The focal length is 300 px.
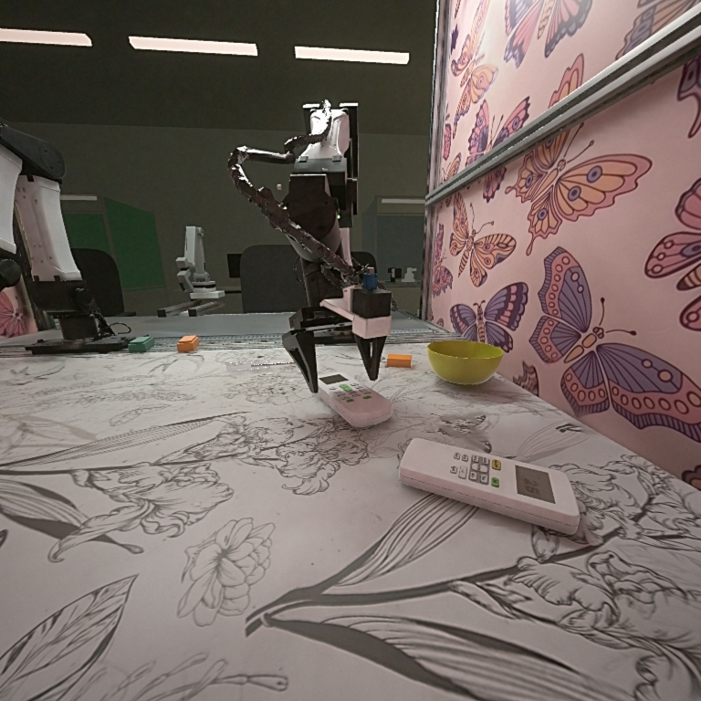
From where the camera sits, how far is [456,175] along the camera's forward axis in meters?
0.72

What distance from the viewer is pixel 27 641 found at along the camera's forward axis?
0.472 ft

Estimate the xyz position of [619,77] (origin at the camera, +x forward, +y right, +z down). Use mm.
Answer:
(327, 297, -302)

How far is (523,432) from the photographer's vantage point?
32.2cm

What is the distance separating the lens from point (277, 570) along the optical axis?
176 mm

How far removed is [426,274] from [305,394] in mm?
720

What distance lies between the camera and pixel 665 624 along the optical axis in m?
0.15

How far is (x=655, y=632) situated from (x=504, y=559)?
0.219ft

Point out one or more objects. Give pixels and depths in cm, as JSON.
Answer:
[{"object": "white remote control", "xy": [361, 402], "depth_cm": 35.2}, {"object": "lime green bowl", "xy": [448, 354], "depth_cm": 51.5}]

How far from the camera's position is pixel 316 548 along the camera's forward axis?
0.623 ft

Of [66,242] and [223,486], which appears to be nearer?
[223,486]

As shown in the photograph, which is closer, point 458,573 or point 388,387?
point 458,573

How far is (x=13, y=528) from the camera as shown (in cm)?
20.8

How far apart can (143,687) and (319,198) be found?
341 mm

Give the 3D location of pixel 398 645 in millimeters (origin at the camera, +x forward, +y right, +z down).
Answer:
(140, 23, 140)

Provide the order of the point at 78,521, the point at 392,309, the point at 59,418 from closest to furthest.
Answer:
the point at 78,521, the point at 59,418, the point at 392,309

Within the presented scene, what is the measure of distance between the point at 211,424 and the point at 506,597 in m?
0.31

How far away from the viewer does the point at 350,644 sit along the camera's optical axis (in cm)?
14.1
